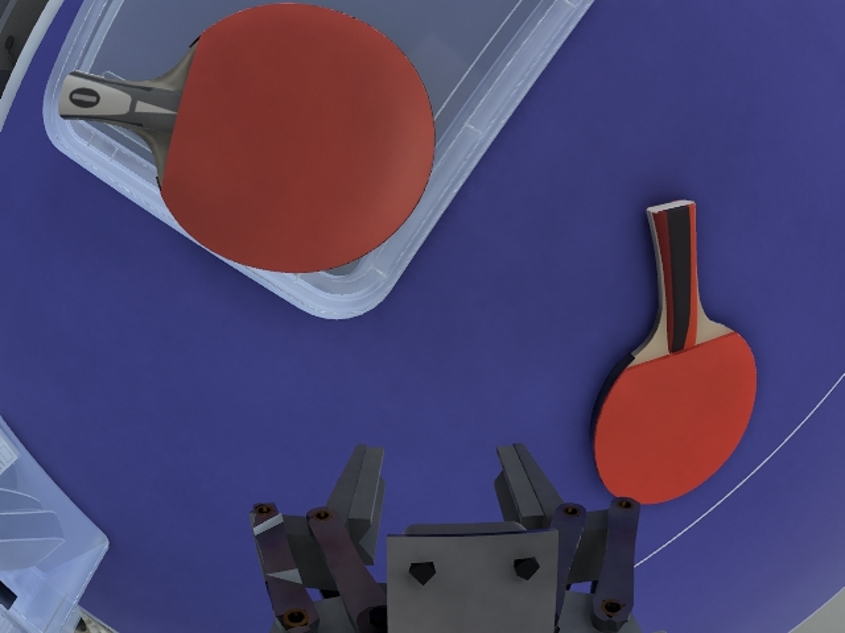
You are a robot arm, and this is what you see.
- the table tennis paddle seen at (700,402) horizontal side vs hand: right
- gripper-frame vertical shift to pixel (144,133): up: 17.3cm
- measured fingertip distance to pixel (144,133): 25.1cm
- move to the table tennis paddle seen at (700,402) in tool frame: right: 20.6cm / down: 1.4cm / forward: 9.3cm
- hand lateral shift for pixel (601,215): right: 10.4cm
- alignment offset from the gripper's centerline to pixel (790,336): right: 30.9cm / up: 3.5cm
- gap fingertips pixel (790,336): 32.6cm
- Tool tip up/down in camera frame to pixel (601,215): up
